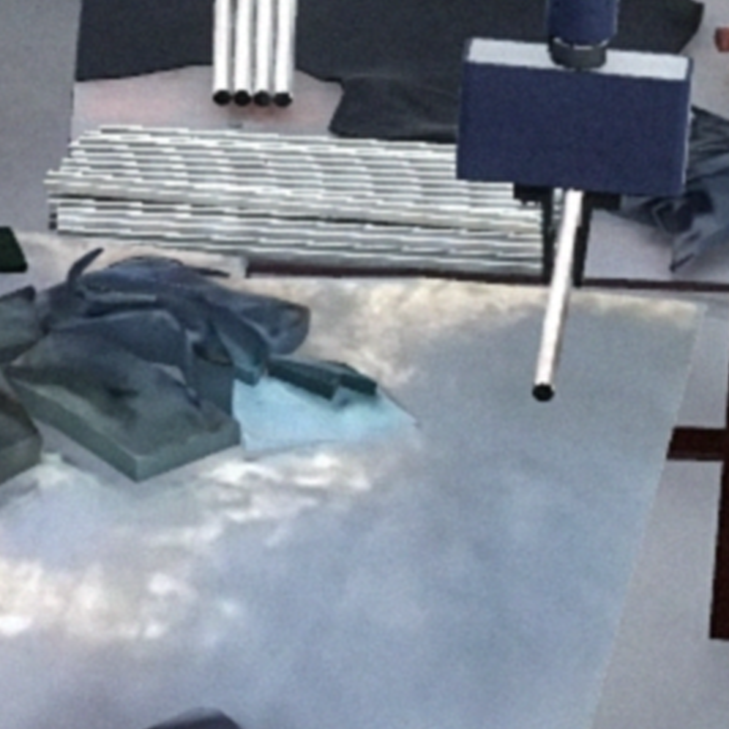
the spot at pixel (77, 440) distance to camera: 4.14 m
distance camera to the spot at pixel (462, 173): 4.14 m
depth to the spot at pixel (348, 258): 4.43 m
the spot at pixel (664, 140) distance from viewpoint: 4.11 m
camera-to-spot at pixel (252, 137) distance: 4.60 m
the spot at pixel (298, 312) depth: 4.29 m
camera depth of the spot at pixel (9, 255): 4.38 m
